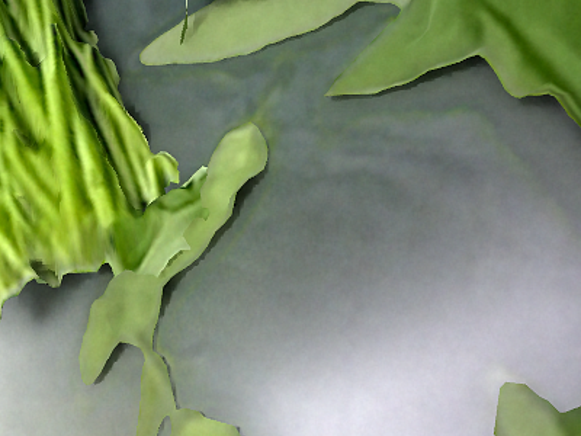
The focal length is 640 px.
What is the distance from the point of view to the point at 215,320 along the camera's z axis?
282mm

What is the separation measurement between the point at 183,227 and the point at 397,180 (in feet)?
0.335

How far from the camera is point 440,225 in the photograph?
0.823ft

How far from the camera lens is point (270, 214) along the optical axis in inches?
11.30

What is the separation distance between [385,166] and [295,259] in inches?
2.13

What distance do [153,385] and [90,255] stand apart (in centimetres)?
7.1

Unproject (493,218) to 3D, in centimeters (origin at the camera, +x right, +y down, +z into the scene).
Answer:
(7.7, 0.1, 24.3)

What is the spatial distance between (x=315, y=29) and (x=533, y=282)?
0.155 metres

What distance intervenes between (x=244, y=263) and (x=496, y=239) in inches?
4.26

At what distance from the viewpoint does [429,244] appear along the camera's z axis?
25.0 centimetres

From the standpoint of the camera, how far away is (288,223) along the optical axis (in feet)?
0.924

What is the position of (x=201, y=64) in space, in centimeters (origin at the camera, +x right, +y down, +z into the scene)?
(-4.4, -7.5, 33.3)

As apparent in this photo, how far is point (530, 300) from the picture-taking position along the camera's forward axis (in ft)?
0.745

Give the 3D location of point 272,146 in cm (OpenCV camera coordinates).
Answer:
(-0.8, -3.2, 29.8)

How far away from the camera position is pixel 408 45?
281 mm

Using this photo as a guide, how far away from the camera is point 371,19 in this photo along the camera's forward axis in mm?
296

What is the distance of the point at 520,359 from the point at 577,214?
5.6 cm

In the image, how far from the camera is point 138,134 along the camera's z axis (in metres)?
0.327
